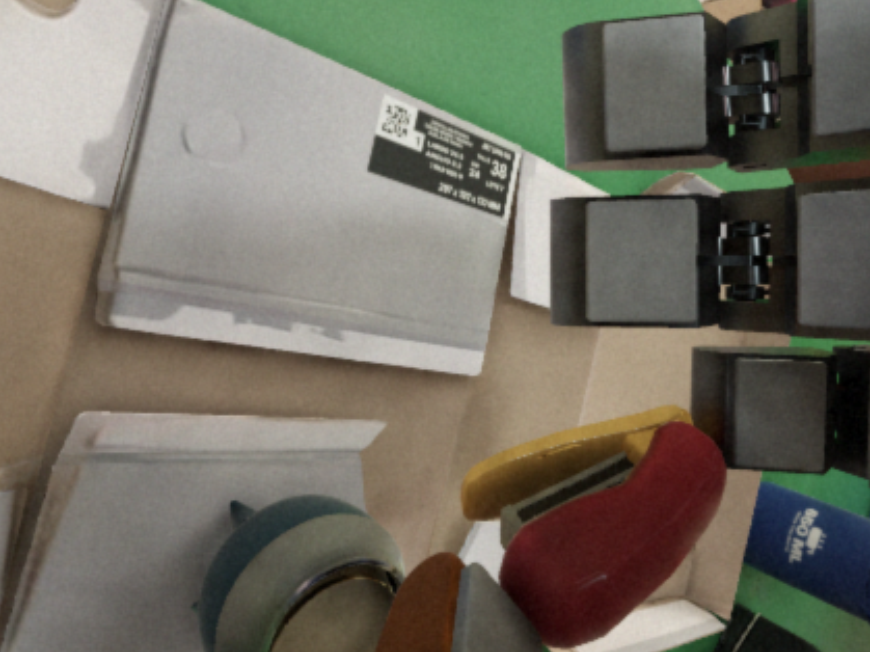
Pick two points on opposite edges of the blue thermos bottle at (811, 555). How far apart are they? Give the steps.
Actual span: about 8.1 cm
Opposite edges: (799, 589), (831, 504)
Apparent span = sqrt((831 - 799)^2 + (589 - 504)^2) = 91 px
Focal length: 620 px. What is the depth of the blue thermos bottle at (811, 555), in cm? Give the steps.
Distance = focal length * actual span / apparent span = 620 * 8.1 / 91 = 55.2 cm
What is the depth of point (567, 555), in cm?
12.0
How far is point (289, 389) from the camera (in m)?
0.30
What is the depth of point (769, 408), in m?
0.15
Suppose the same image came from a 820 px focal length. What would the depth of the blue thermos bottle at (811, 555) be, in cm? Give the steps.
Distance = focal length * actual span / apparent span = 820 * 8.1 / 91 = 73.0 cm
